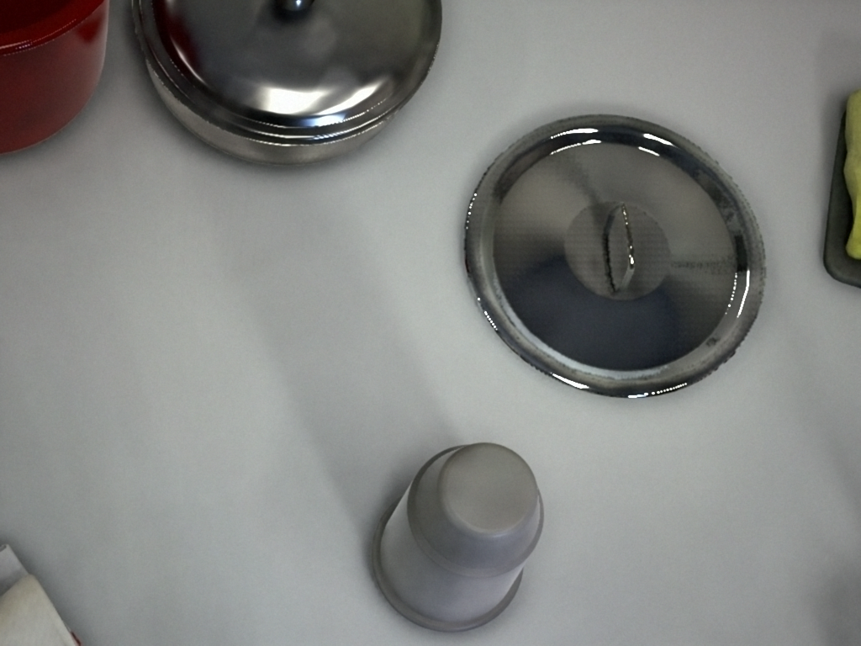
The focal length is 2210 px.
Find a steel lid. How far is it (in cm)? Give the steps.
Pixel: (629, 222)
Edges: (475, 186), (753, 325)
Size in pixels = sqrt((753 - 475)**2 + (325 - 186)**2) = 311 px
True size ~ 10.0 cm
Distance from the camera = focal length * true size / size in pixels = 2210 * 10.0 / 311 = 71.1 cm
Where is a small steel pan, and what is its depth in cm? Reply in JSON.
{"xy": [276, 156], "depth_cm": 69.7}
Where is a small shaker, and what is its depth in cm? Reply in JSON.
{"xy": [488, 500], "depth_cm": 60.2}
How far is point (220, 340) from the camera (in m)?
0.684
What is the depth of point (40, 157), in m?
0.697
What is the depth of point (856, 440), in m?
0.705
